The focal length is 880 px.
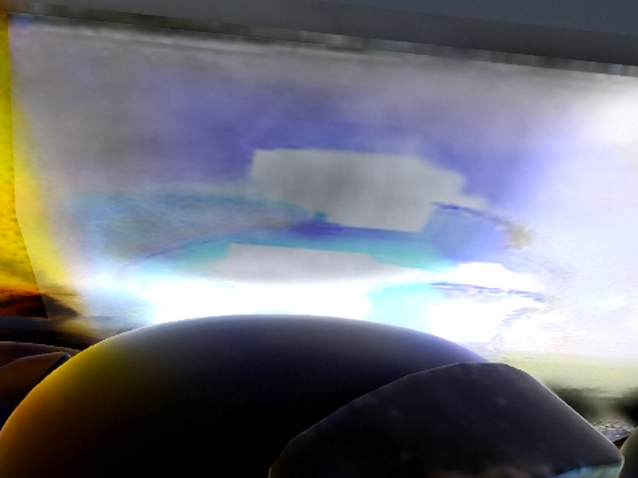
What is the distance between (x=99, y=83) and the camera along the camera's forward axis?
4.69 inches

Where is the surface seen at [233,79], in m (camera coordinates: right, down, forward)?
(-0.012, -0.022, 0.118)

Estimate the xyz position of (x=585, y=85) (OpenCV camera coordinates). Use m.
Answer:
(0.036, -0.021, 0.120)

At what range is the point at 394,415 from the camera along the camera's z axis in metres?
0.084

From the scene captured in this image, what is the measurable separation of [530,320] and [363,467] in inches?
5.16

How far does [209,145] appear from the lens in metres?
0.134

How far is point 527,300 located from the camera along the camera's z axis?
192 millimetres

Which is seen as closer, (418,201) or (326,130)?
(326,130)

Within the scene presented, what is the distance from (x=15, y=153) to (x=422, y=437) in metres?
0.085

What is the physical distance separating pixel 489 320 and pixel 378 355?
0.104m

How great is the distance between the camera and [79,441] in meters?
0.096

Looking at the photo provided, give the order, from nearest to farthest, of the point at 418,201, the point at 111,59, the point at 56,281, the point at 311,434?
the point at 311,434
the point at 111,59
the point at 418,201
the point at 56,281

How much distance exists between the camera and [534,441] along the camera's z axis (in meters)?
0.084

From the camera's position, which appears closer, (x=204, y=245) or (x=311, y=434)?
(x=311, y=434)

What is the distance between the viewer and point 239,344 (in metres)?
0.103

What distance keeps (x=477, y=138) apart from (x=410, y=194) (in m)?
0.020

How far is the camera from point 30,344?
0.215m

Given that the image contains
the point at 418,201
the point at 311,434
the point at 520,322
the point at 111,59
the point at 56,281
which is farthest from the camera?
the point at 520,322

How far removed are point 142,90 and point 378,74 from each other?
33 mm

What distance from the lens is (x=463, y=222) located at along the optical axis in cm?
15.8

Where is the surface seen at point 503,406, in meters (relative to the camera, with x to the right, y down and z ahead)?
(0.018, 0.017, 0.087)

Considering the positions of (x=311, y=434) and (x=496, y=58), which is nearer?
(x=311, y=434)

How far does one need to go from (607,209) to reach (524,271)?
0.093 ft
